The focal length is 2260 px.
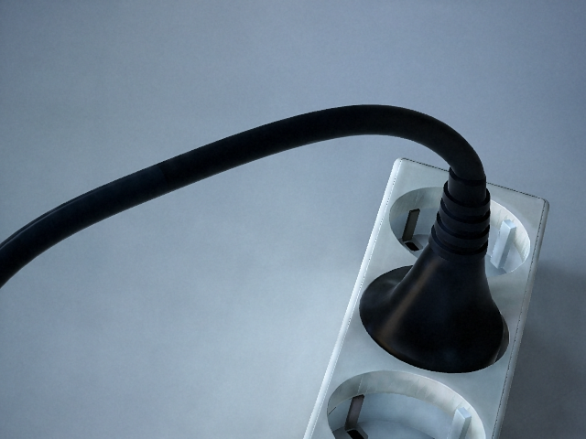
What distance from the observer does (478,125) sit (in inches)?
28.83

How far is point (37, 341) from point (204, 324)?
1.90 inches

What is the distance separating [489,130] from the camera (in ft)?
2.399

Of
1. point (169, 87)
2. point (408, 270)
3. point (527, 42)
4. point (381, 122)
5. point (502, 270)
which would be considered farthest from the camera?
point (527, 42)

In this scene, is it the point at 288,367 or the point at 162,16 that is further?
the point at 162,16

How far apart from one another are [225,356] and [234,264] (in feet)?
0.133

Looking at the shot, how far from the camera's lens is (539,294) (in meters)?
0.667

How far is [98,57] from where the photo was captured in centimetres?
72.0

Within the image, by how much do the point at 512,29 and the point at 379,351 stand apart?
0.245m

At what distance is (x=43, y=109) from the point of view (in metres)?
0.692

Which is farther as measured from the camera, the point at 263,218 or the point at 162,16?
the point at 162,16

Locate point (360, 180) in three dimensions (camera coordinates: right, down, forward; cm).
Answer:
(2.1, -1.2, 69.5)

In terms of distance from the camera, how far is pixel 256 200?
0.677 m

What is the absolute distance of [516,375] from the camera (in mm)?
636

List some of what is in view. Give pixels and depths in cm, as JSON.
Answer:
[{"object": "black power cable", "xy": [319, 123], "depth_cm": 50.8}]

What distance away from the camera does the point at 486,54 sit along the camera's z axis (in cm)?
76.8

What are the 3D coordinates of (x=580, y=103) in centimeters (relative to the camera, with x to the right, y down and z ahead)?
(9.6, -3.9, 75.5)

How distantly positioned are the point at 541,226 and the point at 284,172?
100mm
